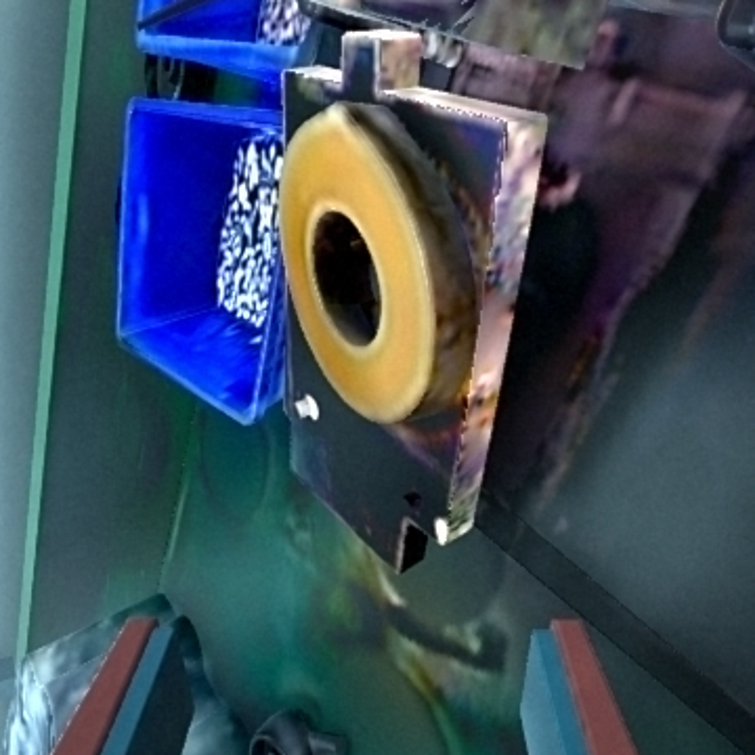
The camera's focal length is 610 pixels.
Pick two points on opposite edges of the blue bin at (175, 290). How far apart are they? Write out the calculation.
Physical size ≈ 12.3 cm
Edges: (200, 103), (200, 396)
Size in pixels = 396 − 103 = 293 px
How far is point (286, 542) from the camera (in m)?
0.323
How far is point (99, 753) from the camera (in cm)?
7.3
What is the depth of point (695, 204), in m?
0.138
